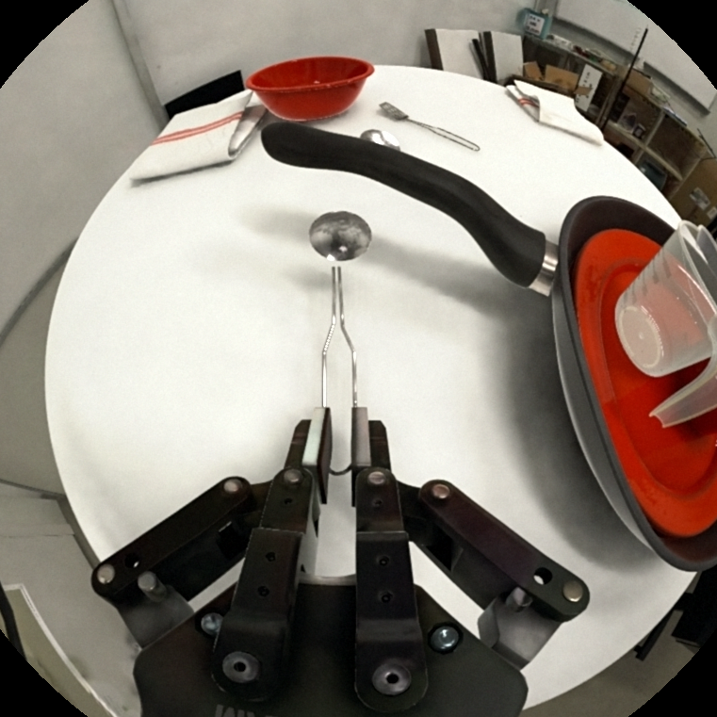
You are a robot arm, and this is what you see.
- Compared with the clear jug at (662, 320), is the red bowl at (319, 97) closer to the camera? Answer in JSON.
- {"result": false}
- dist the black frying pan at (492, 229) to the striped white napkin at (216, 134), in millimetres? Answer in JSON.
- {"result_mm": 338}
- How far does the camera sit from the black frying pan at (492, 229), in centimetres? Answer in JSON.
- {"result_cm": 14.5}
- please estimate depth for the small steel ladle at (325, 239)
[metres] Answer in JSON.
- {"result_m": 0.166}
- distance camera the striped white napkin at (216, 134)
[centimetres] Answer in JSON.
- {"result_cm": 27.4}
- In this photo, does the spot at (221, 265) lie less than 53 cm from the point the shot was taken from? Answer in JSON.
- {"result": true}
